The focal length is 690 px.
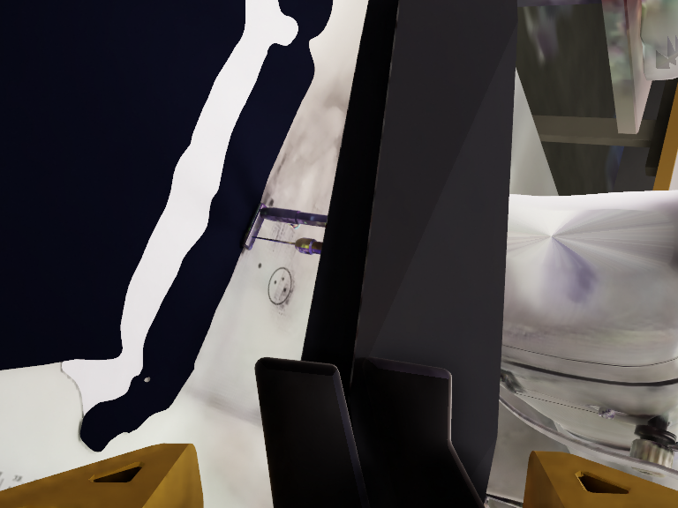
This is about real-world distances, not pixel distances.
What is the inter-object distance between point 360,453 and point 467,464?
16 mm

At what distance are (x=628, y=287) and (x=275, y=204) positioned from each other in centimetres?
21.7

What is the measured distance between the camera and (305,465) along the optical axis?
9.1 cm

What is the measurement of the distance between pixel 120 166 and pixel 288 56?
0.136 metres

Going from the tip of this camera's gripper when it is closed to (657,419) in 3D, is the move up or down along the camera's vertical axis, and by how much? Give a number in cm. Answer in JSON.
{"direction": "down", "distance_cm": 4.0}

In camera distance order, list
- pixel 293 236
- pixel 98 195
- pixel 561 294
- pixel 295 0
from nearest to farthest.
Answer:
pixel 561 294
pixel 98 195
pixel 295 0
pixel 293 236

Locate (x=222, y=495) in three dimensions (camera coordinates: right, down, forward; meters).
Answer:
(-0.069, 0.144, 0.411)

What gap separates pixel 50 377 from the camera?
29.8 centimetres

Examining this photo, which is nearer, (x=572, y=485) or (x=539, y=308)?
(x=572, y=485)

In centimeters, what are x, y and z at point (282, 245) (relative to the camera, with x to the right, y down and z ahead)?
(-3.5, -0.5, 42.5)

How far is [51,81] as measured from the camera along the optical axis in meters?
0.277

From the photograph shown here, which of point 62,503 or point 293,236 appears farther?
point 293,236

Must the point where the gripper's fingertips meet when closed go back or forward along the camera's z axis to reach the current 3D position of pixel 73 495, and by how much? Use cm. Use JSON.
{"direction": "back", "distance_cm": 1.9}

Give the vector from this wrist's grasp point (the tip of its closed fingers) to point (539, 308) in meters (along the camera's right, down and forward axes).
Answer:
(0.077, -0.008, 0.178)

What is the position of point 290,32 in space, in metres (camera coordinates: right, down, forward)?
(-0.028, -0.129, 0.399)

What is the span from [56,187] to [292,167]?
6.48 inches

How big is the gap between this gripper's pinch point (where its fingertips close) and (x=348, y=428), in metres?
0.006

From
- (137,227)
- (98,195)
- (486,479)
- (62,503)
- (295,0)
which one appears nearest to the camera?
(62,503)

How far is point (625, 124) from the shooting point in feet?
4.905

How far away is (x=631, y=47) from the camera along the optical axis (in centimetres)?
131.3

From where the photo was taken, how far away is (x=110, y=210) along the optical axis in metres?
0.310

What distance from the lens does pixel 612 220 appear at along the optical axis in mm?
275

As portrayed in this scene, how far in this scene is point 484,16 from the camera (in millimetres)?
110

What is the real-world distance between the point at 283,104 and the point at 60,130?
0.493 ft

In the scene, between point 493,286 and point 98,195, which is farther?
point 98,195

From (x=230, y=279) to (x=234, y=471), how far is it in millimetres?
121

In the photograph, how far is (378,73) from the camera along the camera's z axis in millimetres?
114
